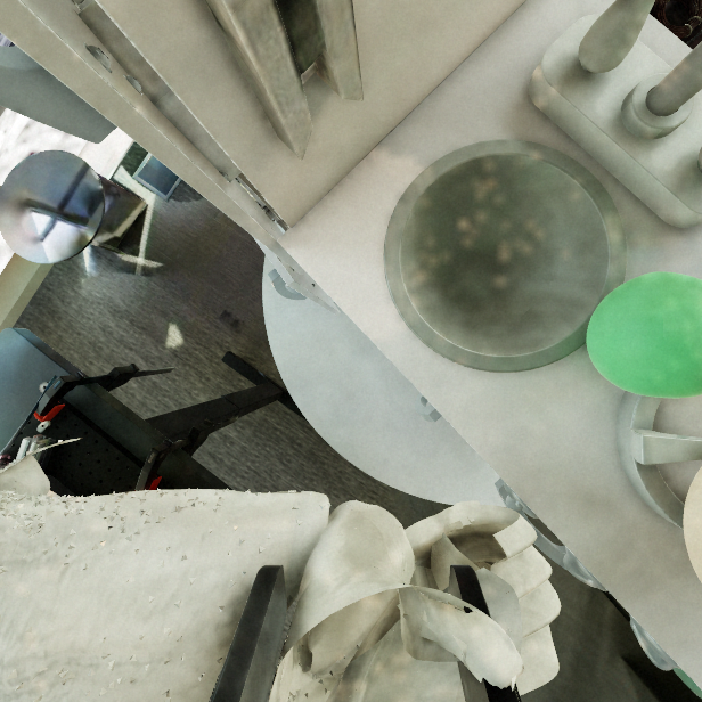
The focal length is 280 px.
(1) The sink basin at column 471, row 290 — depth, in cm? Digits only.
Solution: 25.1
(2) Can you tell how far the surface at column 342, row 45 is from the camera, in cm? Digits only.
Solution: 10.5
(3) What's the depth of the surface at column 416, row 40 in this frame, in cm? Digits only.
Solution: 14.9
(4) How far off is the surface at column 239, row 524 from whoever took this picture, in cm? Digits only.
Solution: 9.8
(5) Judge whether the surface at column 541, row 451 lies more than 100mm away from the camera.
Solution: Yes.
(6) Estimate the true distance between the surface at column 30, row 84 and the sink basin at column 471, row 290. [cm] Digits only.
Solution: 27.0
